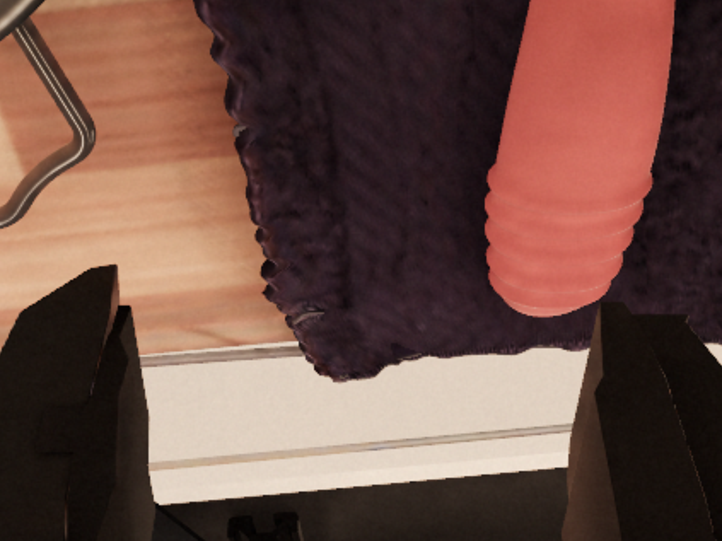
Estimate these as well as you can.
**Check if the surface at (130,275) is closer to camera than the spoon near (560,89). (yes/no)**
no

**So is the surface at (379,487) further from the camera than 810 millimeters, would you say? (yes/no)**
no

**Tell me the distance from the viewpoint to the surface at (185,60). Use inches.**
6.9

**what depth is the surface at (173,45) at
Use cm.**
17.2

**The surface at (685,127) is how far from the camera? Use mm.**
175

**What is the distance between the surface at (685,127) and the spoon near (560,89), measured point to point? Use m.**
0.028

